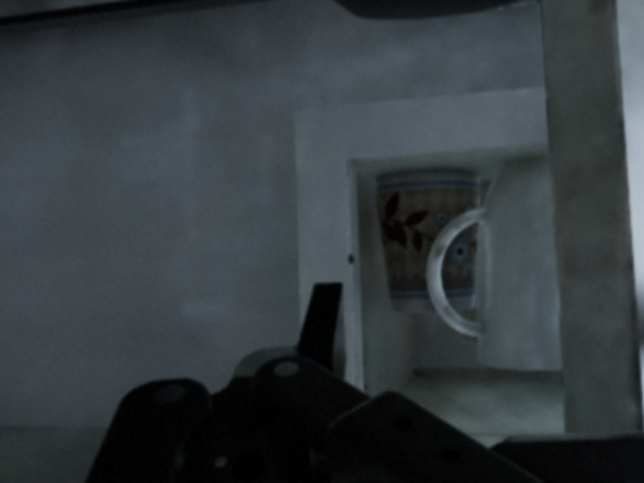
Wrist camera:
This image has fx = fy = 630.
depth of the surface at [351, 244]
42.7 centimeters
Tell me the sideways distance I'd have to cover to line up with the surface at [351, 244].
left 5.7 centimeters
